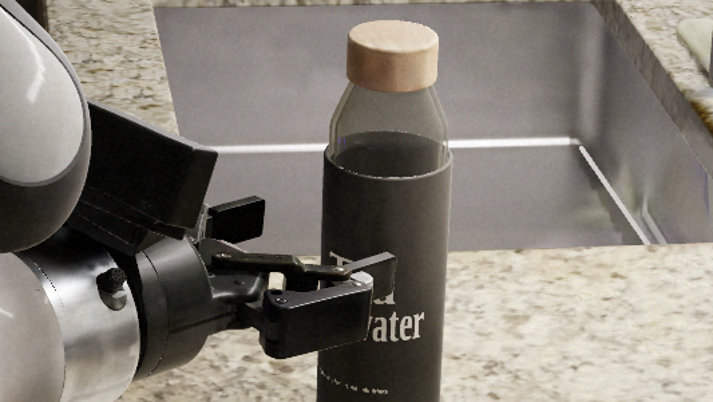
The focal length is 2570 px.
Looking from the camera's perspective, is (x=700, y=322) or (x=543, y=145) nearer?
(x=700, y=322)

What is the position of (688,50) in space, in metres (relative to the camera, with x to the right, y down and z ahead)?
(0.256, -0.116, 1.984)

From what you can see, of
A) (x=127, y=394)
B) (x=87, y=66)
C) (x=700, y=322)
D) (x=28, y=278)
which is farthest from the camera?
(x=87, y=66)

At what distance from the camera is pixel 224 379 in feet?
4.779

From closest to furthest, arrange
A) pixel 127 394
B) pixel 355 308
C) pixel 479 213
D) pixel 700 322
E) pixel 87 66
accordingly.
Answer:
1. pixel 355 308
2. pixel 127 394
3. pixel 700 322
4. pixel 87 66
5. pixel 479 213

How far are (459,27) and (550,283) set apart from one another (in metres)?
0.636

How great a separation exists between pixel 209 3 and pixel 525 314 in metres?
0.670

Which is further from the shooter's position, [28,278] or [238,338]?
[238,338]

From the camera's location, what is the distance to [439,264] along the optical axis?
134.7cm

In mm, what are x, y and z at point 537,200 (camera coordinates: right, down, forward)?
(150, -1, 2138)

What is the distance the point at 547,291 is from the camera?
5.177 feet

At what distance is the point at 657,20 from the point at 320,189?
1.036 feet

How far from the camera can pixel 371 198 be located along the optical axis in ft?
4.317

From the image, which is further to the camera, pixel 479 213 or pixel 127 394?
pixel 479 213

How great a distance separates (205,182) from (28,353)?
0.109m

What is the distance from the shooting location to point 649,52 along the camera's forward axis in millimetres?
1993

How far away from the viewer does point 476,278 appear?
159.2 centimetres

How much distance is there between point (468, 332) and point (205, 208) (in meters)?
0.260

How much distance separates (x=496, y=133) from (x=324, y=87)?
6.28 inches

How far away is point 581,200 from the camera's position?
2.140 metres

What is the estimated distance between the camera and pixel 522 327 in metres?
1.531

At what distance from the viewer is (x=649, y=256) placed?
64.18 inches

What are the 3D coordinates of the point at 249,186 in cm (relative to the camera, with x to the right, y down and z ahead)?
(-8.9, -1.2, 214.1)
